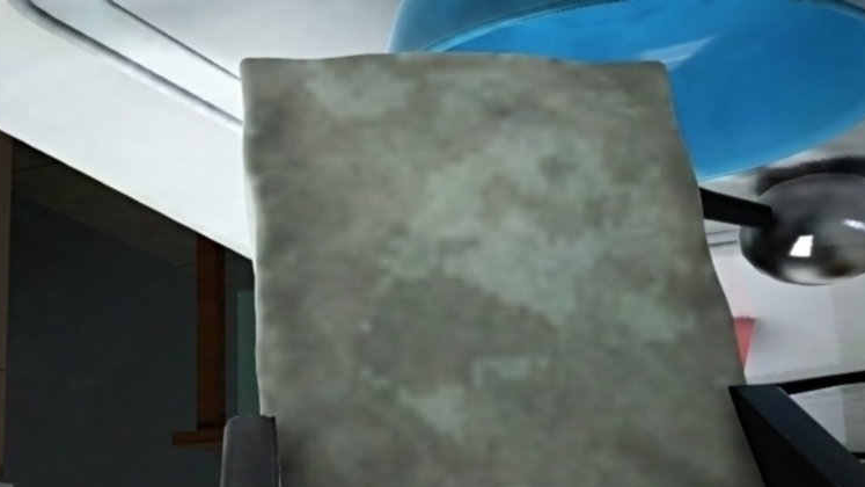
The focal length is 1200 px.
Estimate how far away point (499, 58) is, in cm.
19.8
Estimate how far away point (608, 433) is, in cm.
15.8
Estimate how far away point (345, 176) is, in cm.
18.5
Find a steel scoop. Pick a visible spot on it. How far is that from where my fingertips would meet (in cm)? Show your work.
Where the fingertips would meet: pixel (491, 445), depth ~ 17.2 cm
Steel scoop: pixel (819, 237), depth ~ 41.4 cm
Ahead = object depth - fingertip depth = 41.4 - 17.2 = 24.2 cm
Right of the fingertips ~ 15.7 cm
Down from the fingertips ~ -5.7 cm
Distance = sqrt(ahead**2 + right**2 + down**2) = sqrt(24.2**2 + 15.7**2 + (-5.7)**2) = 29.4 cm
